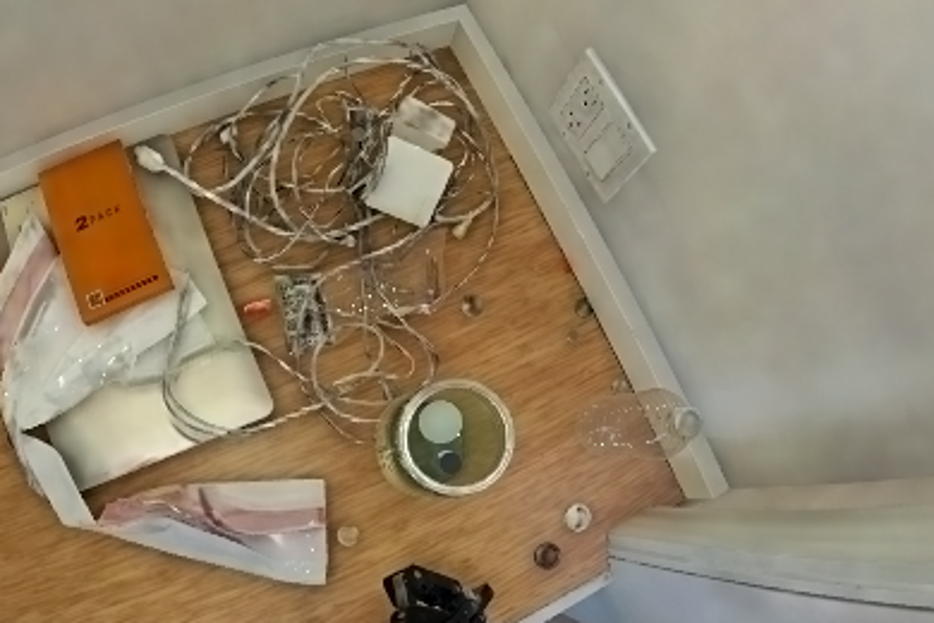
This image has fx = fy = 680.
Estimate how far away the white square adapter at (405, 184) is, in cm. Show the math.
Actual size: about 7.2 cm
Edges: (392, 215), (423, 148)
Apparent size = sqrt((423 - 392)^2 + (215 - 148)^2) = 74 px
Depth = focal length * actual size / apparent size = 680 * 7.2 / 74 = 66.2 cm
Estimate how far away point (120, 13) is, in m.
0.506
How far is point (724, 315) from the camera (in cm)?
53.9
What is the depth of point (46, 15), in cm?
46.1
